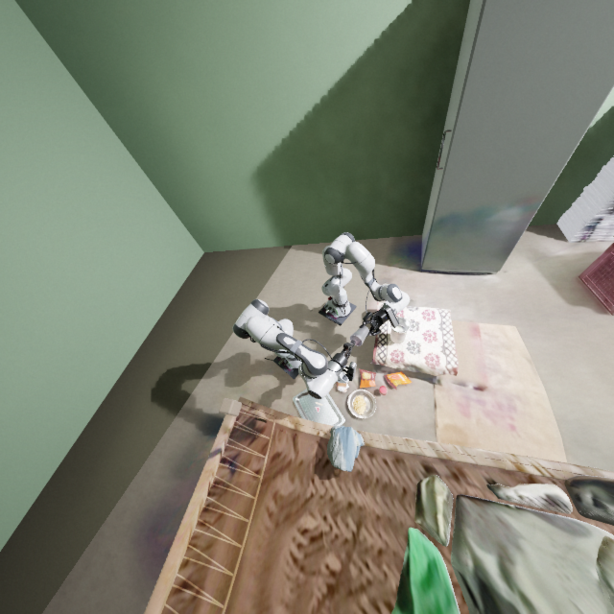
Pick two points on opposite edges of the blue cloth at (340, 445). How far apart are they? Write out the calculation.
True span ≈ 13.9 cm
Opposite edges: (329, 440), (358, 454)
Apparent span = √((358 - 329)² + (454 - 440)²) = 32 px
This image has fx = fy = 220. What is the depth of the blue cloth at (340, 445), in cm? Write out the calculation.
Depth = focal length · true span / apparent span = 220 · 13.9 / 32 = 95.6 cm
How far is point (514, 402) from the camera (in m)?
1.278
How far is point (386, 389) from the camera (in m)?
1.440
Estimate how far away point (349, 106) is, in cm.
159.9
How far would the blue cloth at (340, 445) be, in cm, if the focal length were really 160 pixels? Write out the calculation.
Depth = focal length · true span / apparent span = 160 · 13.9 / 32 = 69.5 cm
